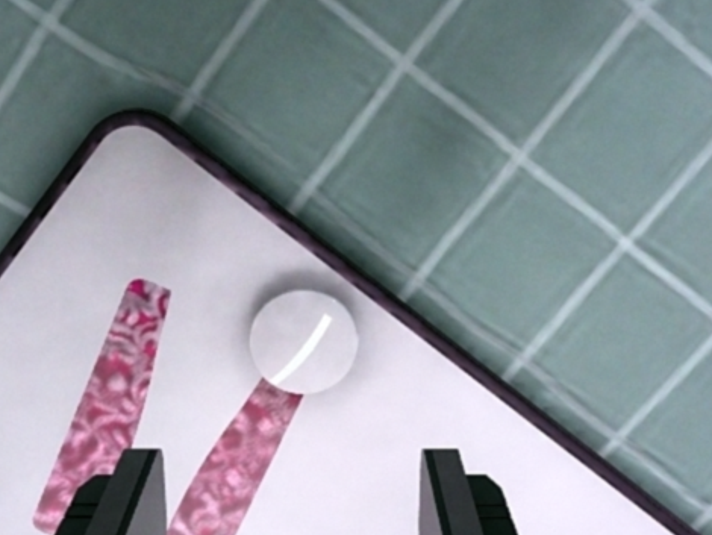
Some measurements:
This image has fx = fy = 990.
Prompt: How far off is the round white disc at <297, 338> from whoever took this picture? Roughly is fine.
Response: 10 inches

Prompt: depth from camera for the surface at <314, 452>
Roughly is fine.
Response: 11 inches

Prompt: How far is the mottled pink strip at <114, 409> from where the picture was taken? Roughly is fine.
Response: 11 inches

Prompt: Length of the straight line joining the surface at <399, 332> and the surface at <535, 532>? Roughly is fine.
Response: 3 inches

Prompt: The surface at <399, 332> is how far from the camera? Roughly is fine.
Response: 11 inches

